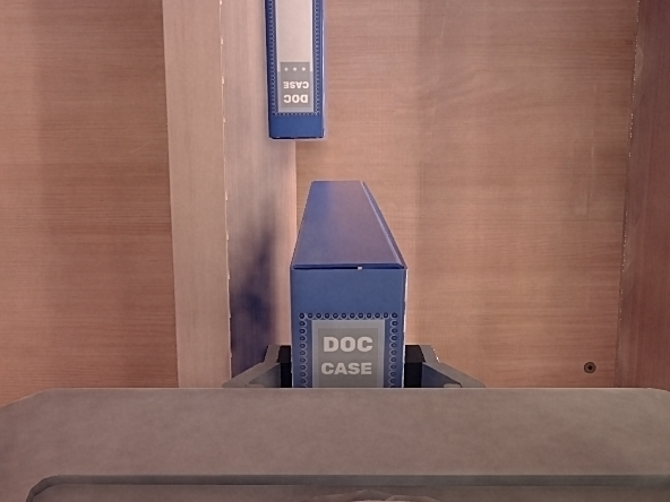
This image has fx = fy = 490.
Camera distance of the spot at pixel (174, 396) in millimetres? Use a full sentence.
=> The spot at pixel (174, 396) appears at a camera distance of 139 mm.
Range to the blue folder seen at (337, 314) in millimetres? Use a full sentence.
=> The camera sees the blue folder seen at (337, 314) at a depth of 159 mm.
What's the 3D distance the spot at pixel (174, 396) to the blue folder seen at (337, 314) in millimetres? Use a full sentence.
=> A straight line from the spot at pixel (174, 396) to the blue folder seen at (337, 314) would be 54 mm long.
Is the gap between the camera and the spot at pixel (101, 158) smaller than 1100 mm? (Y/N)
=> Y.
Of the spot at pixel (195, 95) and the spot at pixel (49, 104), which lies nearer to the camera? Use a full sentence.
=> Looking at the spot at pixel (195, 95) and the spot at pixel (49, 104), the camera sits closer to the spot at pixel (195, 95).
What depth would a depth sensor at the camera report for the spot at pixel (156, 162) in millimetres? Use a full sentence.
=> The distance from the camera to the spot at pixel (156, 162) is 570 mm.
